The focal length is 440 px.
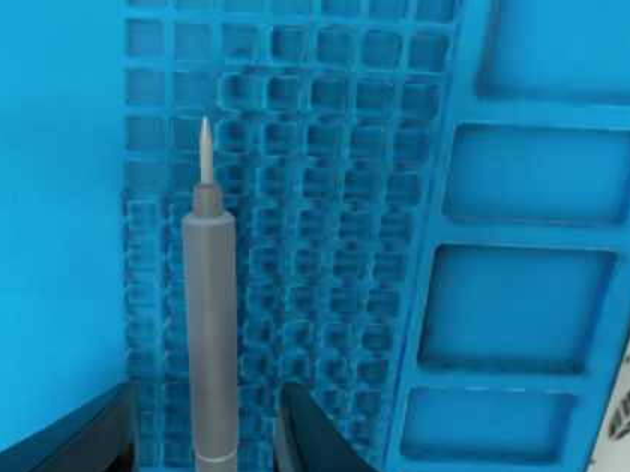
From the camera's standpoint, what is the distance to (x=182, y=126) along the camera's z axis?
0.270 ft

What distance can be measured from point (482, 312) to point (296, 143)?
5.6 centimetres

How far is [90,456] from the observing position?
0.206 ft

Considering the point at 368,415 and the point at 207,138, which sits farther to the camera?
the point at 368,415

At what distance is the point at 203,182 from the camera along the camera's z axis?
0.257 feet

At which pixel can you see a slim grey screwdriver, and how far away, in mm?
(218, 243), 78 mm

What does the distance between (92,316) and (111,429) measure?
0.027 meters

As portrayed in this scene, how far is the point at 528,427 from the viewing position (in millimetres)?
114

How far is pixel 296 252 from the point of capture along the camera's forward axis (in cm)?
9.3

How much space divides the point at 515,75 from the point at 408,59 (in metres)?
0.021

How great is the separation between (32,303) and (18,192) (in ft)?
0.079

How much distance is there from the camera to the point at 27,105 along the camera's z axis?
75 mm

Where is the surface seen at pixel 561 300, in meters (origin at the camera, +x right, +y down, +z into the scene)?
(0.053, 0.014, 0.104)

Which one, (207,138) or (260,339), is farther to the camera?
(260,339)

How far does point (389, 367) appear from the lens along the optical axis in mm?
101

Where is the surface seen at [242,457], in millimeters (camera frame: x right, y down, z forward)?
(-18, 55, 107)

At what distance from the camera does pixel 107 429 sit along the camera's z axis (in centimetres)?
6.9

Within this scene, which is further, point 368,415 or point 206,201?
point 368,415
